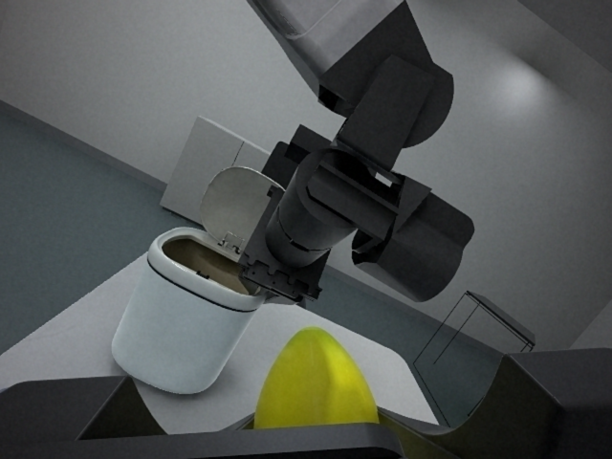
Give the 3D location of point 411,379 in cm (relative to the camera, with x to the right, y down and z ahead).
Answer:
(22.0, 31.1, 61.3)

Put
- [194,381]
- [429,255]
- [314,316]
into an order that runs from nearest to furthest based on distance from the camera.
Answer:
[429,255]
[194,381]
[314,316]

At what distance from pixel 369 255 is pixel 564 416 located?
0.525 ft

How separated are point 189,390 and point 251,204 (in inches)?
8.38

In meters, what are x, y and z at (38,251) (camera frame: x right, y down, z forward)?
(-1.253, 0.101, 1.382)

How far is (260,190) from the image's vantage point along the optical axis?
358mm

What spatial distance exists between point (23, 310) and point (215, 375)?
1216 millimetres

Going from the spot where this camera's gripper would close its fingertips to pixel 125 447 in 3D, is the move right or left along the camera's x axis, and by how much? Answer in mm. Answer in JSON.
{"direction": "left", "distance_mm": 24}

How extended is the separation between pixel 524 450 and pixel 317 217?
139 millimetres

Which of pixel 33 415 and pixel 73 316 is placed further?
pixel 73 316

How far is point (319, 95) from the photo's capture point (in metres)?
0.206

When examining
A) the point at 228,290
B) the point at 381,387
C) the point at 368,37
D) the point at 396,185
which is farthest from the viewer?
the point at 381,387

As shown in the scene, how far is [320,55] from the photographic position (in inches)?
6.21

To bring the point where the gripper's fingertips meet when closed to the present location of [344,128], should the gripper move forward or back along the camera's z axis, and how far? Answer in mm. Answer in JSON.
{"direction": "forward", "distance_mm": 19}

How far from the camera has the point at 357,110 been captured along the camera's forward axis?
15.7 cm

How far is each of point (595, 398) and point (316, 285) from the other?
0.767 feet

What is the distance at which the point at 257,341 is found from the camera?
469mm

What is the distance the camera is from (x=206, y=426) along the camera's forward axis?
1.000 feet

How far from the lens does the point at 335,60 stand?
15.8 centimetres

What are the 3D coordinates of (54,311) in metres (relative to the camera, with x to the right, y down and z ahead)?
(-0.974, 0.317, 1.143)

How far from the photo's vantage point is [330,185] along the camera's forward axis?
18.0cm

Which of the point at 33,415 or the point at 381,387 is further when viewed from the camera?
the point at 381,387

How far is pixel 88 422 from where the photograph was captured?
0.128ft

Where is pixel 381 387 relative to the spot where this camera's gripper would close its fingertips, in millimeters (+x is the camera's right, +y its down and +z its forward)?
(131, 194, 388)

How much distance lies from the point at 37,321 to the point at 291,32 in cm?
139.7

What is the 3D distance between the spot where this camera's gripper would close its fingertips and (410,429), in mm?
65

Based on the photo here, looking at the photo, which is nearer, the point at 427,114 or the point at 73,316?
the point at 427,114
